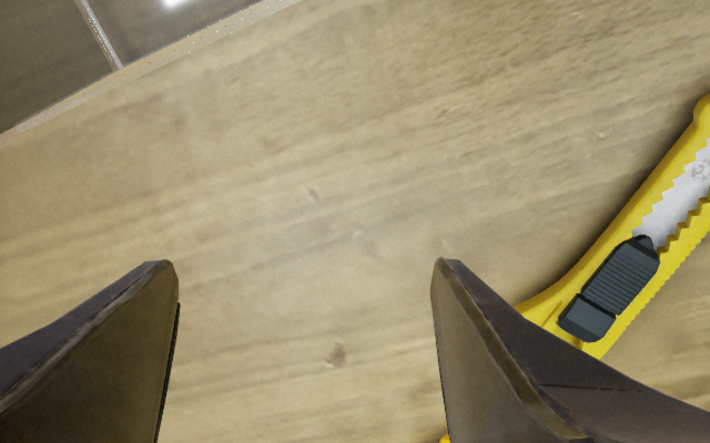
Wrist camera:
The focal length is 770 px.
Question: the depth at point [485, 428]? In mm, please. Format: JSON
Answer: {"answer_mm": 102}

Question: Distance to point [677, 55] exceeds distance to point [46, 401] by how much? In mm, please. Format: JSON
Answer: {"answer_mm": 127}

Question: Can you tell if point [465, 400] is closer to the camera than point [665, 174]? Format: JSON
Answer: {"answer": true}

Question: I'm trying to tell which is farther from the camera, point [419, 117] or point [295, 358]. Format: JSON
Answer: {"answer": "point [295, 358]"}

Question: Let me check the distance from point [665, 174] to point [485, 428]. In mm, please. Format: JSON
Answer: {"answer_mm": 144}

